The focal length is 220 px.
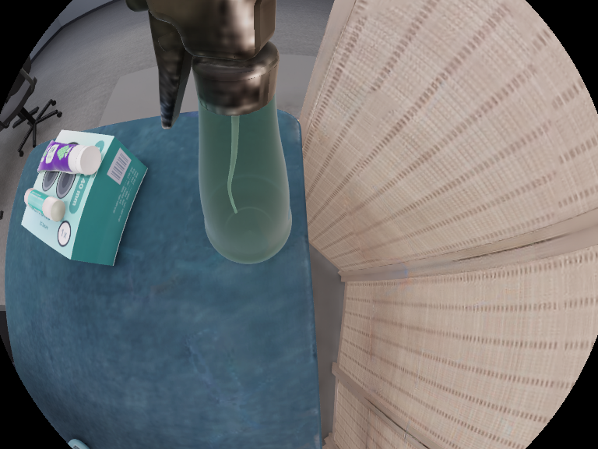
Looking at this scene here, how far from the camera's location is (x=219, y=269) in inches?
10.80

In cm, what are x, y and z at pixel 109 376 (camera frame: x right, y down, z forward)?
(-29.5, 23.7, 18.9)

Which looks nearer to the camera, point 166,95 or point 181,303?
point 166,95

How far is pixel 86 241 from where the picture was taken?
0.174 m

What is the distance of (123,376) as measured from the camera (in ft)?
0.647

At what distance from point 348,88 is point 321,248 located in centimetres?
75.0

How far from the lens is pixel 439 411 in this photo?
0.971 ft

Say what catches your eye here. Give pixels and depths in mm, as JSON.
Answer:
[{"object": "green spray bottle", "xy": [226, 150], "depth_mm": 83}, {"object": "toothpaste tube", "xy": [63, 152], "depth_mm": 139}]

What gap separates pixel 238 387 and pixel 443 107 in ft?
1.538

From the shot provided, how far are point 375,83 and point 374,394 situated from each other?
33.36 inches

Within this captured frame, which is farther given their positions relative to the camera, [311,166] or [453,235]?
[311,166]

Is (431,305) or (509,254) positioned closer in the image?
(509,254)

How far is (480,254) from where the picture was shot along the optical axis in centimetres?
33.4

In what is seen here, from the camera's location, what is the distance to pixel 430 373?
0.379 m

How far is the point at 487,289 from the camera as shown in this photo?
0.305m

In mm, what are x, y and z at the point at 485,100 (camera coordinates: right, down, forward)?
(227, -151, 167)

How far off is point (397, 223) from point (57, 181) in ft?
2.100

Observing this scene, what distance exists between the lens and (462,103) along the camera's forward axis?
0.195m
